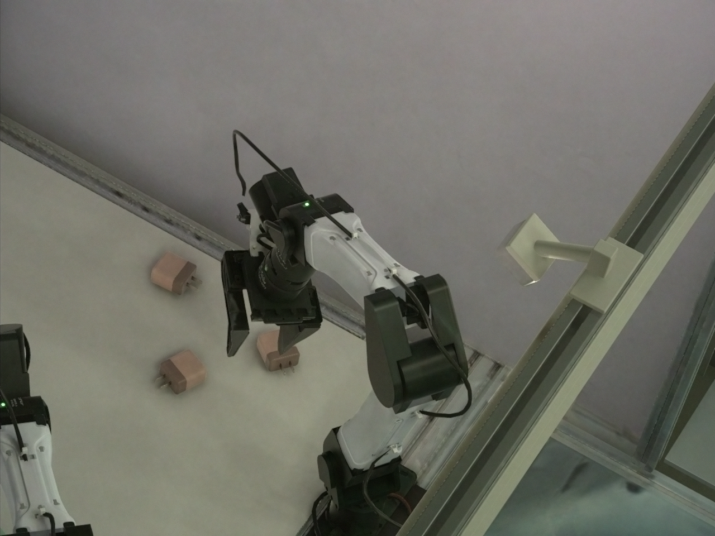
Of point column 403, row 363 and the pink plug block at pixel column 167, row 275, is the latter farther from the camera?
Yes.
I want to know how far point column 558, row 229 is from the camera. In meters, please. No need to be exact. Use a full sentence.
Point column 558, row 229 appears at a camera distance of 3.1 metres.
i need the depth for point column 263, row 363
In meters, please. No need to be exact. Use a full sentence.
In camera coordinates, point column 263, row 363 has a depth of 3.3 metres.
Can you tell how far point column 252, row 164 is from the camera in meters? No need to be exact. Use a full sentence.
The camera is separated from point column 252, row 164 by 3.3 metres.
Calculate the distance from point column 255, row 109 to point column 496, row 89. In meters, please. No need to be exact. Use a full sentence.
The actual distance between point column 255, row 109 and point column 496, row 89 is close to 0.4 metres.
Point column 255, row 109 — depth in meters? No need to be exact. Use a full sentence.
Point column 255, row 109 appears at a camera distance of 3.3 metres.
